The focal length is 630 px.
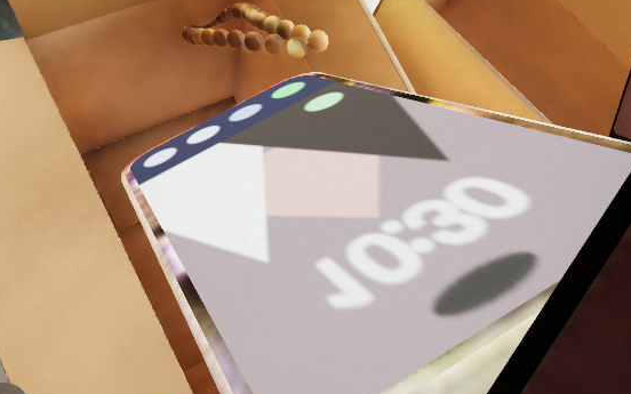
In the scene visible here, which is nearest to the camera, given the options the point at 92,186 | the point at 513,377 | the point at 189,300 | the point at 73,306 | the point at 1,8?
the point at 513,377

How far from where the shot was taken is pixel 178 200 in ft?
0.574

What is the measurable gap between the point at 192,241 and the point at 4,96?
153 mm

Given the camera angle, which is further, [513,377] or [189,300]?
[189,300]

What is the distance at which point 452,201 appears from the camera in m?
0.114

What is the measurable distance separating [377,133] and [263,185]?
31 mm

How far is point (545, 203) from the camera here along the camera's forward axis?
0.330ft

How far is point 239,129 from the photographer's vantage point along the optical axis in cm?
20.8

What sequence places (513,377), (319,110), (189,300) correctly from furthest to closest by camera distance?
1. (319,110)
2. (189,300)
3. (513,377)

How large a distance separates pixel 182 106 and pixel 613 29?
10.23 inches

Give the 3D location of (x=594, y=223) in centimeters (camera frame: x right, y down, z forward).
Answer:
(4.2, 0.4, 9.1)

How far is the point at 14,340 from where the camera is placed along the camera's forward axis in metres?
0.226

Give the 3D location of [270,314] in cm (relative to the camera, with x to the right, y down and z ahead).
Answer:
(-0.8, 2.0, 10.8)

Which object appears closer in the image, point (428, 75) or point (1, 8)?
point (428, 75)

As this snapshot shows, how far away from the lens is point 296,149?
0.170 m

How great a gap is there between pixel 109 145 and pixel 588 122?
0.987ft

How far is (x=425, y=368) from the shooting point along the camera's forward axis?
8.2 cm

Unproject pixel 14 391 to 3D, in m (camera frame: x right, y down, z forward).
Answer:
(-0.041, 0.027, 0.089)

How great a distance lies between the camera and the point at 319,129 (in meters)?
0.176

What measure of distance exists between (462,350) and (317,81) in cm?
14.9

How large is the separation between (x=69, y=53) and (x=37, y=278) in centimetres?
11.3

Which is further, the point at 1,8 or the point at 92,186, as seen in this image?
the point at 1,8

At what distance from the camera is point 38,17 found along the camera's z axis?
264mm
